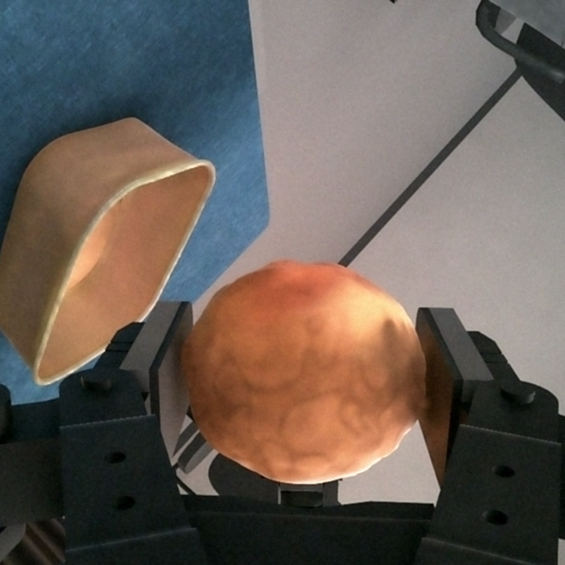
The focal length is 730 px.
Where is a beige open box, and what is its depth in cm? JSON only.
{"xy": [87, 265], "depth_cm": 52.0}
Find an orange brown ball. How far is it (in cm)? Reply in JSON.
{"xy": [284, 403], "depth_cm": 12.6}
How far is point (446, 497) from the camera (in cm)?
7.7
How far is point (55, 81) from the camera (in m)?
0.36
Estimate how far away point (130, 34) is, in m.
0.38
